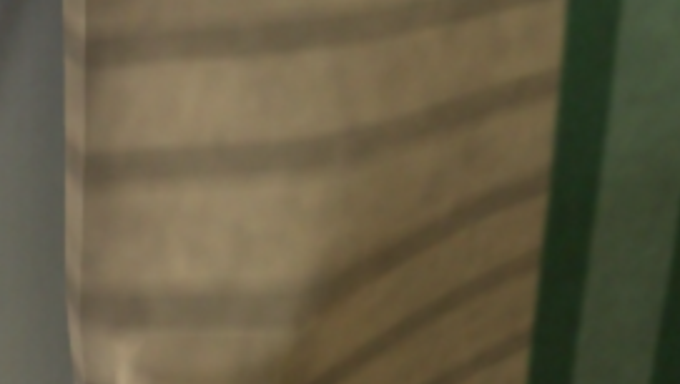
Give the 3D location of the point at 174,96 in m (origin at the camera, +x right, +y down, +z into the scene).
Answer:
(-0.010, -0.006, 0.090)

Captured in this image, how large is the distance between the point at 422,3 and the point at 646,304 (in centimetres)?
3.7

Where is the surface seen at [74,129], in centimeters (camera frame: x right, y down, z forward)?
(-1.6, -0.4, 9.0)

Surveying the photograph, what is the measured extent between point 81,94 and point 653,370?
5.6cm

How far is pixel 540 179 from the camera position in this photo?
10.3 cm

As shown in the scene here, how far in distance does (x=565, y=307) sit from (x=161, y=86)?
0.039 meters

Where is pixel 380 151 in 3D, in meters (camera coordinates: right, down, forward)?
(0.003, -0.003, 0.094)

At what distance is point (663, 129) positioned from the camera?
0.108 meters

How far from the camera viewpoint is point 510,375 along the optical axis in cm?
11.2

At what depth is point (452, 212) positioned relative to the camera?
0.099 metres

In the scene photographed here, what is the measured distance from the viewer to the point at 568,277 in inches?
4.35

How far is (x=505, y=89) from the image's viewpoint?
0.098 m

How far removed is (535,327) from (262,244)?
2.9 cm

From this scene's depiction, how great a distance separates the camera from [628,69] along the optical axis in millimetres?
104

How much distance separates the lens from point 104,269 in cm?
9.1

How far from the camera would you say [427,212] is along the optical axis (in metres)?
0.097
